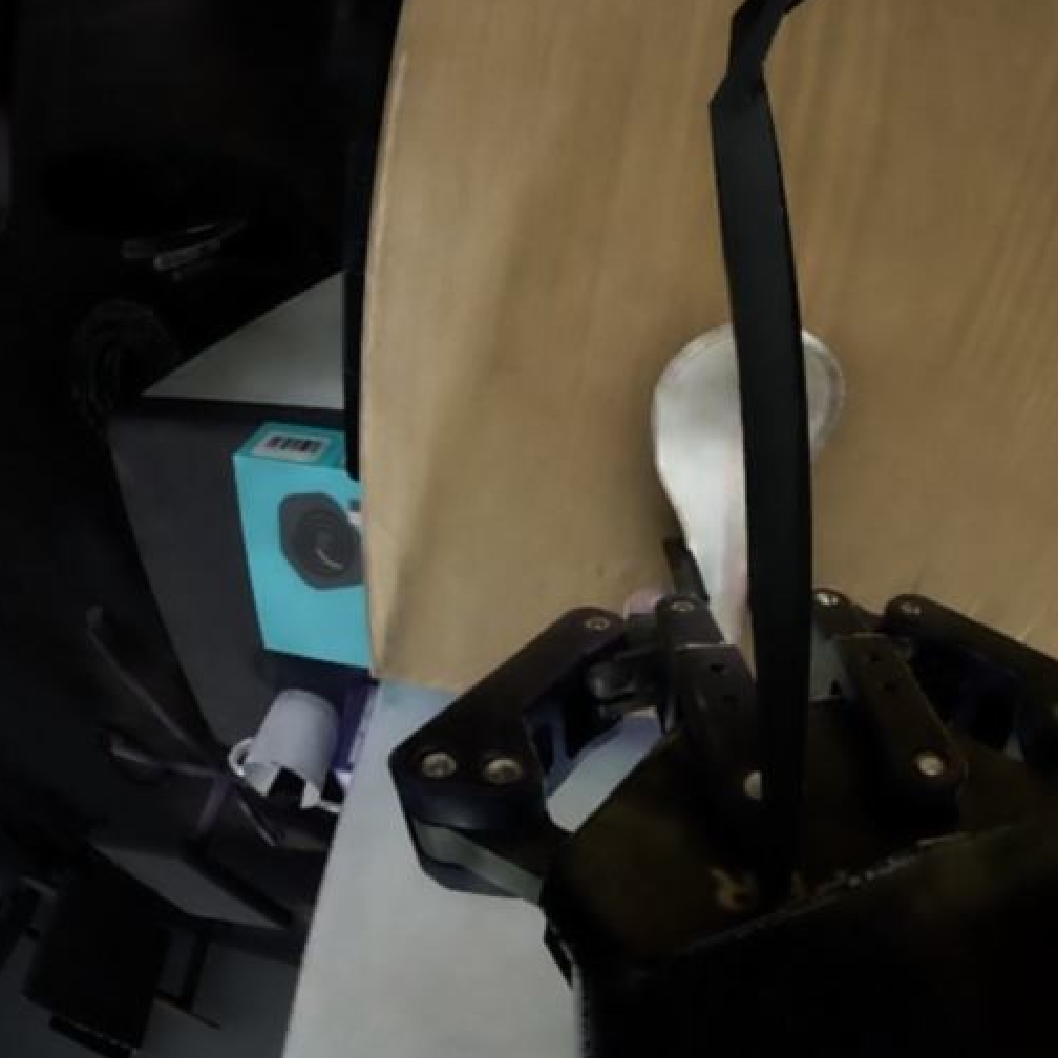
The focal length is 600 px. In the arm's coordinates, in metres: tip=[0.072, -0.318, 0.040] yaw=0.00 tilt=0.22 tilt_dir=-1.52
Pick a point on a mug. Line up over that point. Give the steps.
Mug: at (297, 714)
Spot straight below the gripper: (707, 537)
Offset right in the image ≈ -0.290 m
Offset up in the image ≈ -0.276 m
Image right, in the arm's axes = (cos(yaw), sin(yaw)) = (cos(0.00), sin(0.00)) = (1.000, 0.000)
Image up, in the arm's axes = (-sin(yaw), cos(yaw)) = (0.000, 1.000)
Move = offset right × image right + offset up × image up = -0.290 × (1.000, 0.000) + (-0.276) × (0.000, 1.000) = (-0.290, -0.276) m
New position = tip + move = (0.072, -0.318) + (-0.290, -0.276) = (-0.218, -0.594) m
Distance to move = √((-0.290)² + (-0.276)²) = 0.400 m
Lined up to begin with (within 0.02 m)? 0.400 ≥ 0.02, so no
